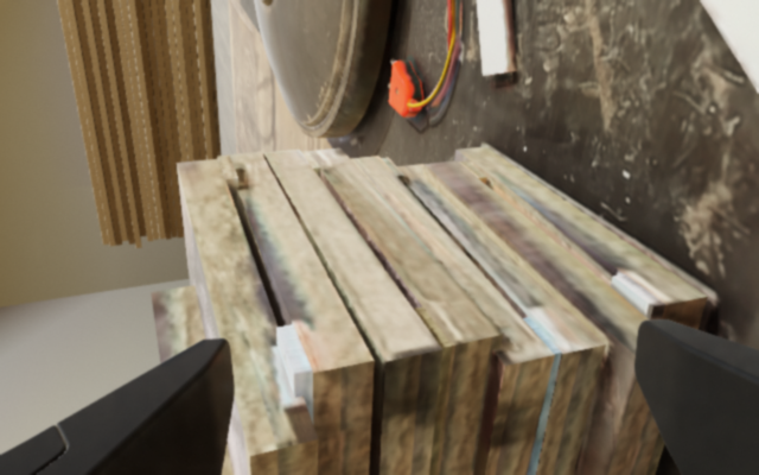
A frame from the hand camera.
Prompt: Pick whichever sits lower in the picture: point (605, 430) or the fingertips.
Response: point (605, 430)

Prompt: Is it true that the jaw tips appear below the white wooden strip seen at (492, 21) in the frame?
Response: yes

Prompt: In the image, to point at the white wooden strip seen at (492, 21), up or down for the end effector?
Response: up

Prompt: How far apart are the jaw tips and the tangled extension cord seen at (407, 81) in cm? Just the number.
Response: 40.5

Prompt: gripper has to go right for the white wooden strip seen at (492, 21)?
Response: yes

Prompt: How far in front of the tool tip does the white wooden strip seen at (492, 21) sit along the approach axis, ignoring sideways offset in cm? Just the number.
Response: 29.8

